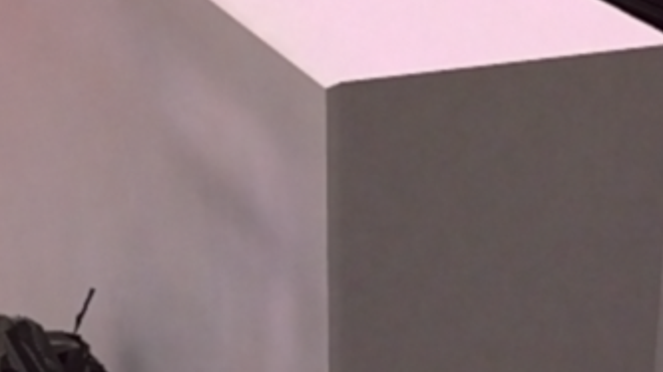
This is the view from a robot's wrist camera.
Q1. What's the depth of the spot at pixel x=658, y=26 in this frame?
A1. 1453 millimeters

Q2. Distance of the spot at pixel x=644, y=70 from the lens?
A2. 73 millimeters

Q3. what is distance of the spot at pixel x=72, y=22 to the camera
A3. 99 millimeters

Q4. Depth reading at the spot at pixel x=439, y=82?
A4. 70 millimeters

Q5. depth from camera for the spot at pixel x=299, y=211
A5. 73 millimeters

